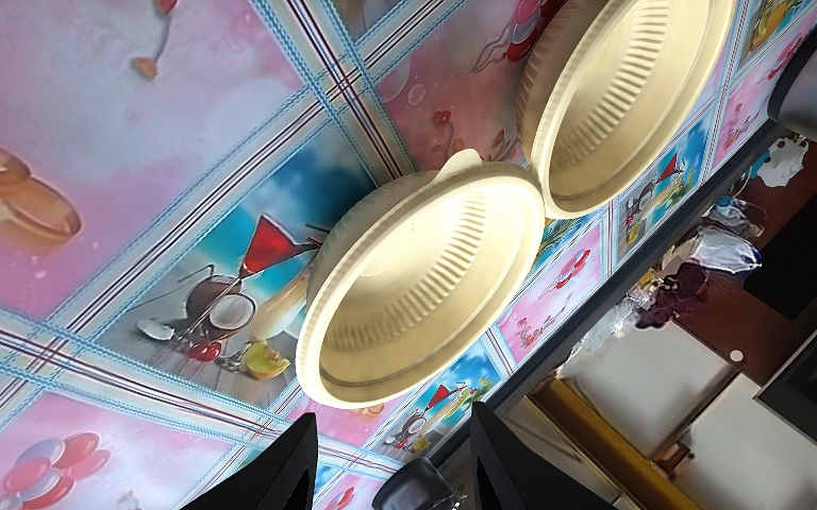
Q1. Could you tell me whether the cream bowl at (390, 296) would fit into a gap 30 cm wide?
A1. yes

